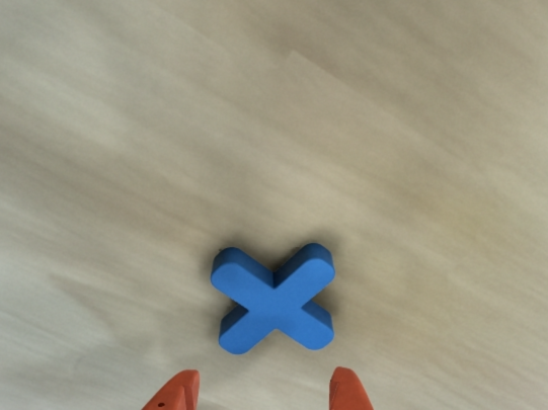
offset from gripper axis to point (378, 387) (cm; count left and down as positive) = (-4.2, 4.6)
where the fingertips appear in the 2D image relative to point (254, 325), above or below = below
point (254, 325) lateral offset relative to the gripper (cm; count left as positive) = 0.3
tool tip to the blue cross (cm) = 2.4
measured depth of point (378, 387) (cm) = 19.4
